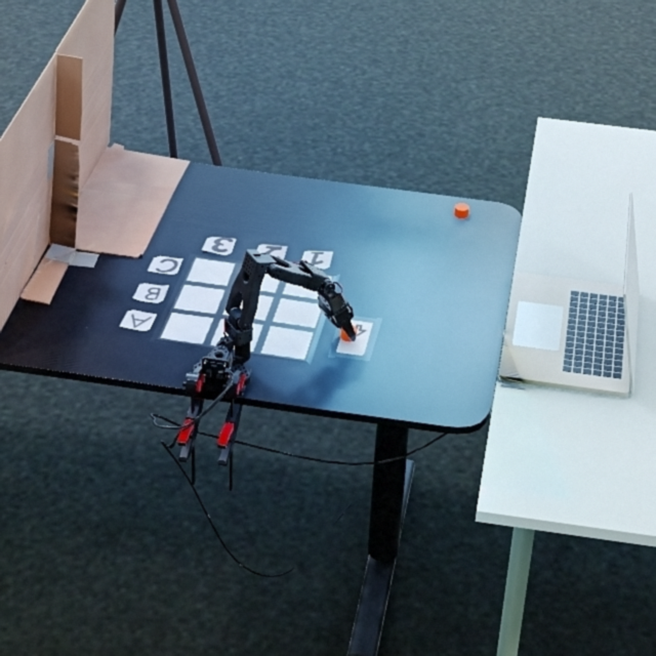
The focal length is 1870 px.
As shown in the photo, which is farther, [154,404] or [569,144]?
[154,404]

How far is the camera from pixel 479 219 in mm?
4022

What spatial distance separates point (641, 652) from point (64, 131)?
1.64 metres

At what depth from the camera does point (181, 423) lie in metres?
4.58

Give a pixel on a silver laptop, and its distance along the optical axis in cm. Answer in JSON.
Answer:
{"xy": [579, 355], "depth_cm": 360.3}

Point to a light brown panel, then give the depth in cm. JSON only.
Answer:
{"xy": [37, 186], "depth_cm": 365.7}

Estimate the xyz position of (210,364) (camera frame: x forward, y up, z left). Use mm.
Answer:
(3442, -67, 216)

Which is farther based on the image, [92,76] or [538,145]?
[538,145]

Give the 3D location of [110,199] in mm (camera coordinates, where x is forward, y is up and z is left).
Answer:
(4022, 276, 468)

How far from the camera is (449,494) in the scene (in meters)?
4.41

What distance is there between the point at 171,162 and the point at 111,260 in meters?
0.40

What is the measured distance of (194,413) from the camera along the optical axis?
3.49 meters

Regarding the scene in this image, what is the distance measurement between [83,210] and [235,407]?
71.2cm

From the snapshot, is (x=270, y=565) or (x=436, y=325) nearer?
(x=436, y=325)

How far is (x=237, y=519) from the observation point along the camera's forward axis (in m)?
4.31

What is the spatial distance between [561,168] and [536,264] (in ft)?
1.30

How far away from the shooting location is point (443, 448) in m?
4.54

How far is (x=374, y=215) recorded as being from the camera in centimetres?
401.9

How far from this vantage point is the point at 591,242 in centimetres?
394.7
